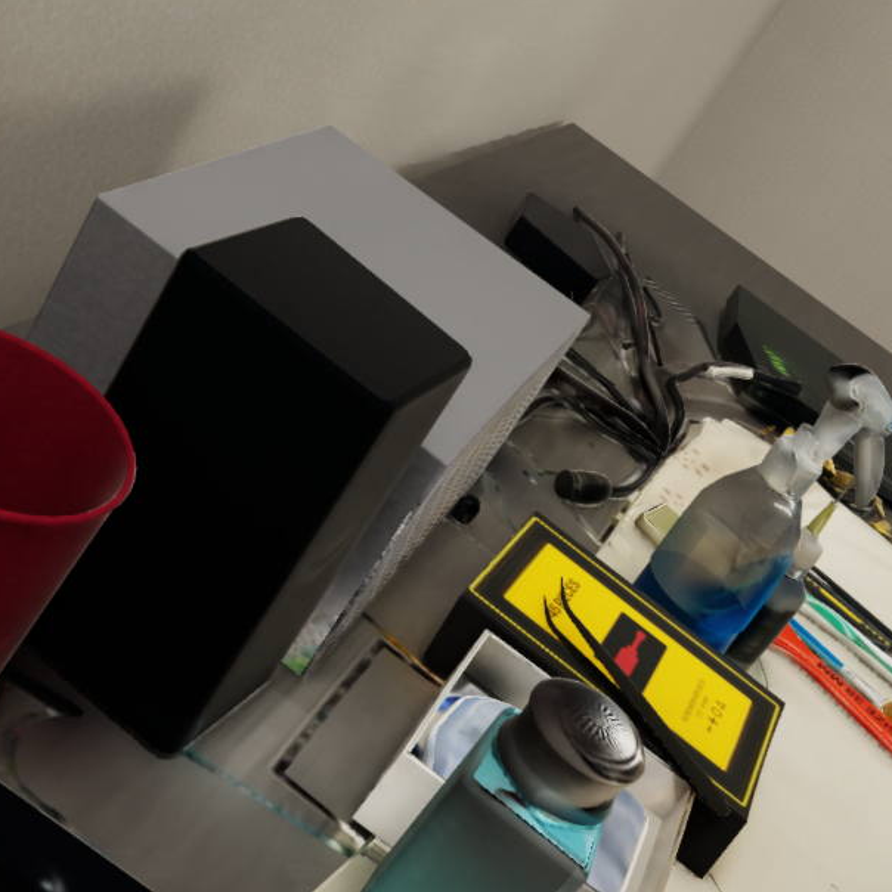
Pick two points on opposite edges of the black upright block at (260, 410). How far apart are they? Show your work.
Physical size ≈ 17.0 cm
Edges: (82, 687), (357, 261)
Apparent size = sqrt((357 - 82)^2 + (687 - 261)^2) = 507 px
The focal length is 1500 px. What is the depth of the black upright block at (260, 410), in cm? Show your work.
Distance = focal length * physical size / apparent size = 1500 * 17.0 / 507 = 50.3 cm
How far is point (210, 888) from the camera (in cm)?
47.2
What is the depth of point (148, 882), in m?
0.461
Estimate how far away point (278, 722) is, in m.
0.551
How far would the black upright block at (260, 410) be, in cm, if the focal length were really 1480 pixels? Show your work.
Distance = focal length * physical size / apparent size = 1480 * 17.0 / 507 = 49.6 cm
